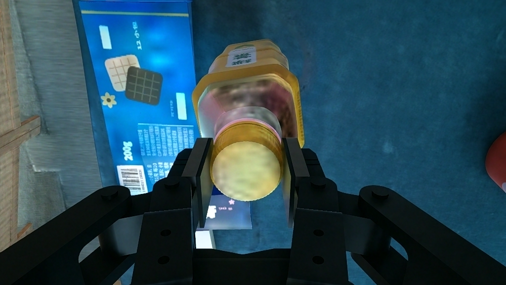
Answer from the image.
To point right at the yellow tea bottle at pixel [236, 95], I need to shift 0.6 cm to the left and 2.2 cm up.
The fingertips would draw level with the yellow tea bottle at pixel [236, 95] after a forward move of 3.2 cm.
